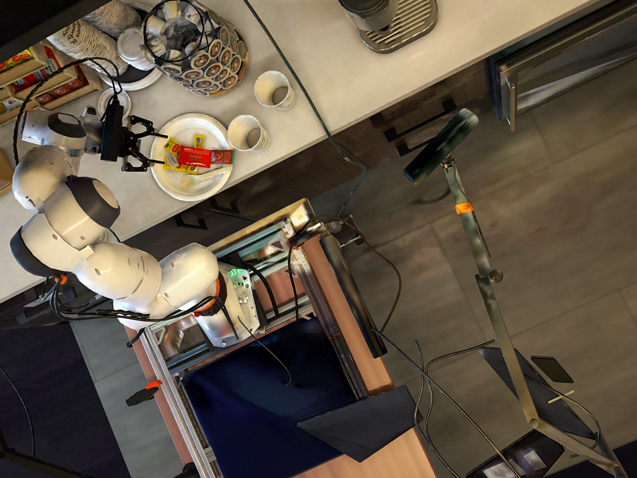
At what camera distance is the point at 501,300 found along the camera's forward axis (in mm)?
2845

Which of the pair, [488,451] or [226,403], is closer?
[226,403]

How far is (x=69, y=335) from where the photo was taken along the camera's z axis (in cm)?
319.4

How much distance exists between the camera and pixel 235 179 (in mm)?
2166

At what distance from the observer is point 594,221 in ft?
9.154

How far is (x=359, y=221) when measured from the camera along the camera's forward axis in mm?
2966

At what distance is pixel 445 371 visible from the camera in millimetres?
2875

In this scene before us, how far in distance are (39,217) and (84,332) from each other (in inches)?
67.41

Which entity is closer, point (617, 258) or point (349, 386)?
point (349, 386)

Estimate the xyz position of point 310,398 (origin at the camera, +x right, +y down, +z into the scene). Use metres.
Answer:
(-0.021, 0.399, 2.122)

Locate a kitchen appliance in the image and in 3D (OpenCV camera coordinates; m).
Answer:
(555,64), at (0.631, -0.464, 2.250)

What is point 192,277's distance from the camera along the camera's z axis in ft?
5.901

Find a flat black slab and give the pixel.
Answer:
(356,423)

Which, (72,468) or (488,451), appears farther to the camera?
(72,468)

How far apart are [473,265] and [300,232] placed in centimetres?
89.3

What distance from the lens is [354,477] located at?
213.8 cm

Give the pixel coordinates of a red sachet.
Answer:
(196,154)

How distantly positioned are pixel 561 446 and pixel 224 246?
3.193ft

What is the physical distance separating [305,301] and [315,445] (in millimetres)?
361

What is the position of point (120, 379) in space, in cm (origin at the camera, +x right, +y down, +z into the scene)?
(-73.6, 52.0, 313.9)
